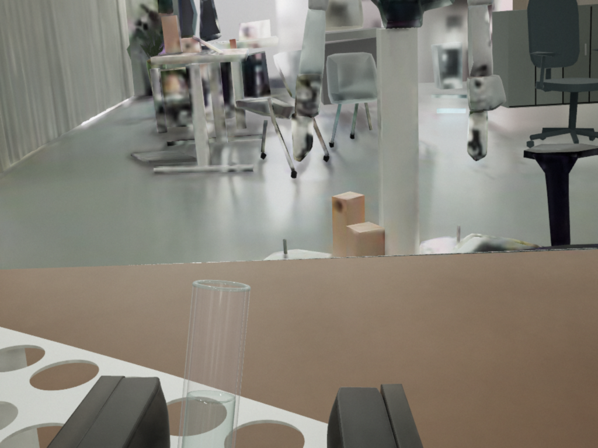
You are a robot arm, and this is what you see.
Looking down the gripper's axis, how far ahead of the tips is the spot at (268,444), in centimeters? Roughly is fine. 19 centimeters
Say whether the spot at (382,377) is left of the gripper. No
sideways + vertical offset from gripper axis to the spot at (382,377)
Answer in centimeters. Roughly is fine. Right 6 centimeters, down 9 centimeters
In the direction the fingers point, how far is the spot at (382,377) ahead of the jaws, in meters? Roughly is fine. 0.26 meters
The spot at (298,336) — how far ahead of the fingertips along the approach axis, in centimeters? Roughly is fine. 32 centimeters
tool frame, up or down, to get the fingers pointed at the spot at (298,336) Down
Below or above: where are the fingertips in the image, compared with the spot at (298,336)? Below
